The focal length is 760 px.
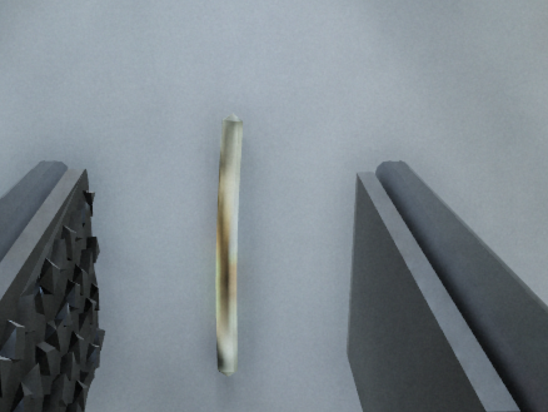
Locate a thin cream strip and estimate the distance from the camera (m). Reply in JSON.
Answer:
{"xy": [234, 127], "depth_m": 0.118}

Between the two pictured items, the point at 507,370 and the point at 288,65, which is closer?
the point at 507,370

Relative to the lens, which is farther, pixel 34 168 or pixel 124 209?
pixel 124 209

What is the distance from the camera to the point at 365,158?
0.403ft

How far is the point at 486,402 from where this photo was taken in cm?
4.4

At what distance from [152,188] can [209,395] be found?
3.6 cm

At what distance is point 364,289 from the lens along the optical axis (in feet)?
0.272

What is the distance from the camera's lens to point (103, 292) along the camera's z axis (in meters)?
0.122

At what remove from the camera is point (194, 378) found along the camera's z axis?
0.125m

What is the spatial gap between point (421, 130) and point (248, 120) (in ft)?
0.092

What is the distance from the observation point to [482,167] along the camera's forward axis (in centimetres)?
12.5

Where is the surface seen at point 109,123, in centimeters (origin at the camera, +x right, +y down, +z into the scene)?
(-2.6, -1.3, 11.8)

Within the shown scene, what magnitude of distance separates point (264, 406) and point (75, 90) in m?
0.060

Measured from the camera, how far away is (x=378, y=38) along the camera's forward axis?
0.121 metres

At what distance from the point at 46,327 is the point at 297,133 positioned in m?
0.063

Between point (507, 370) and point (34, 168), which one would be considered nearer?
point (507, 370)

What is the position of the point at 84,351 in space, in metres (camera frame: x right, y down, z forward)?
(-0.021, 0.016, 0.085)

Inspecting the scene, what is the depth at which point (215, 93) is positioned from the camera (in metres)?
0.119
